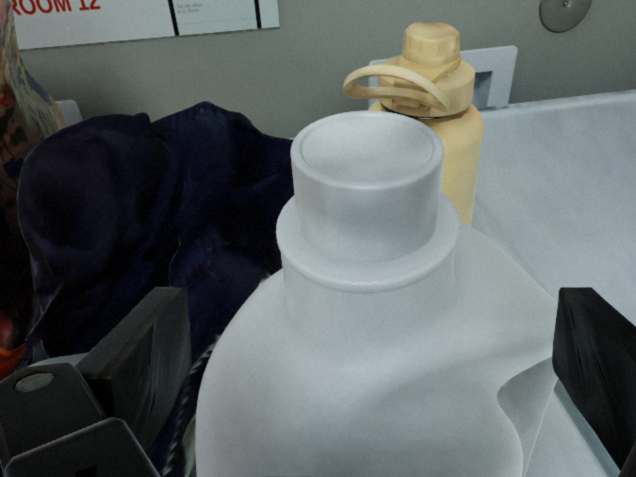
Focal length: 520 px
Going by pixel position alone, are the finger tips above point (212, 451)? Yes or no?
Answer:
yes
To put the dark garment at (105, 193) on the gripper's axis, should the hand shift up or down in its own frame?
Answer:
down
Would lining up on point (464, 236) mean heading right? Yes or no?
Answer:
yes
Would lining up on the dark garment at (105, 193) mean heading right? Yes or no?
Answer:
no
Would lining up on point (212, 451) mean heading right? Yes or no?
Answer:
no
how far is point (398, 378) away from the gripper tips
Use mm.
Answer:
about 42 millimeters
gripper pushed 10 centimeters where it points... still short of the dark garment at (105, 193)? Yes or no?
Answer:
yes
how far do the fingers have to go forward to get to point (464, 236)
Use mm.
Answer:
about 88 millimeters
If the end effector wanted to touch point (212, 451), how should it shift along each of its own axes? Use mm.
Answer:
58 millimeters to the left, 78 millimeters down, 40 millimeters forward
